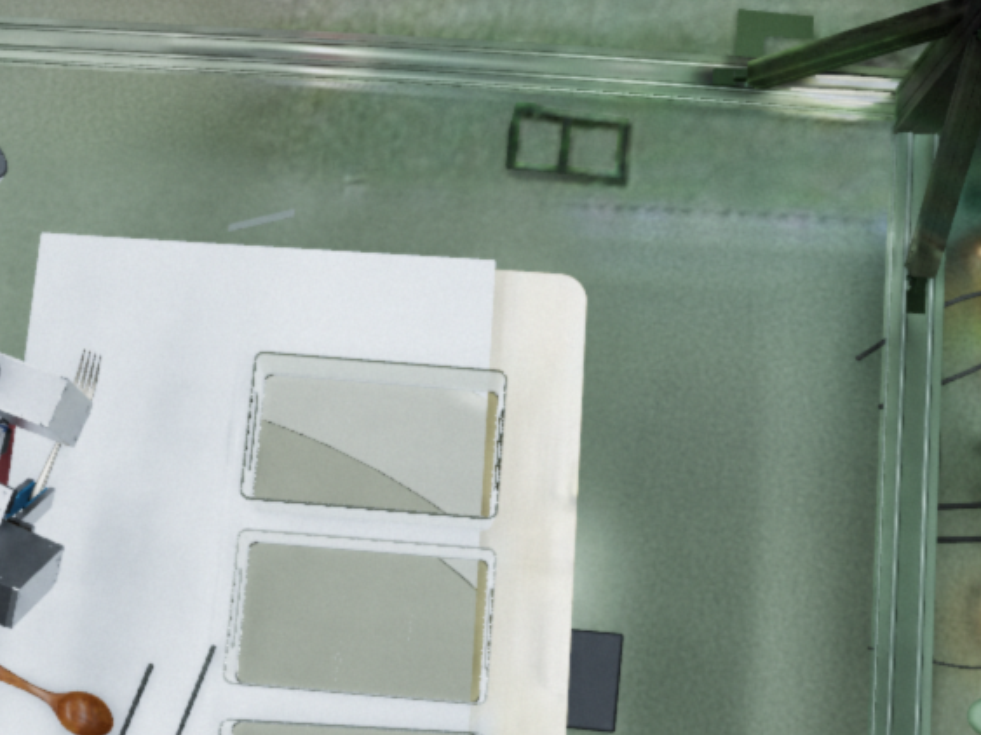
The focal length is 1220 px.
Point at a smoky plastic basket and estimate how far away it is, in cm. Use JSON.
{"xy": [377, 458], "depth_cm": 129.4}
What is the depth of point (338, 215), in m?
2.037
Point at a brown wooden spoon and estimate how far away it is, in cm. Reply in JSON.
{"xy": [91, 713], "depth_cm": 125.5}
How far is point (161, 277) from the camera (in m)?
1.336
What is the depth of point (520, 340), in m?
1.337
